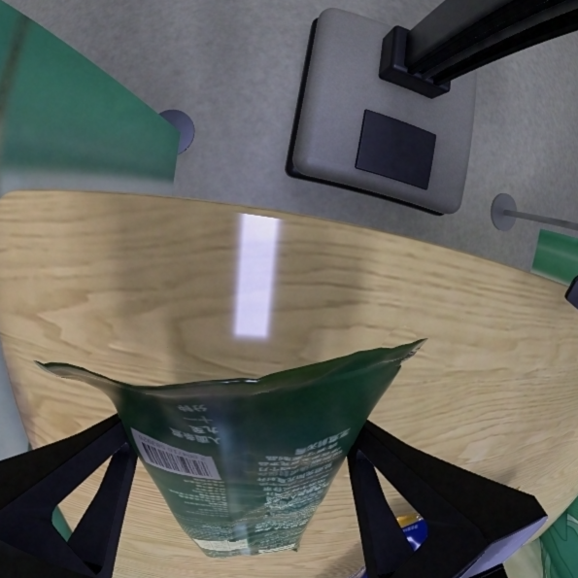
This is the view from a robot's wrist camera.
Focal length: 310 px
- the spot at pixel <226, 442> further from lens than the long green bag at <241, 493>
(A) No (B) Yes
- (A)
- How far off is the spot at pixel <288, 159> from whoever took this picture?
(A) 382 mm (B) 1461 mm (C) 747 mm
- (C)
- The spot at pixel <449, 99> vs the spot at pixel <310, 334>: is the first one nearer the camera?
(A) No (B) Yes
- (A)
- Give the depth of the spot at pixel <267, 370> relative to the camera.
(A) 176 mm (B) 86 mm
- (A)
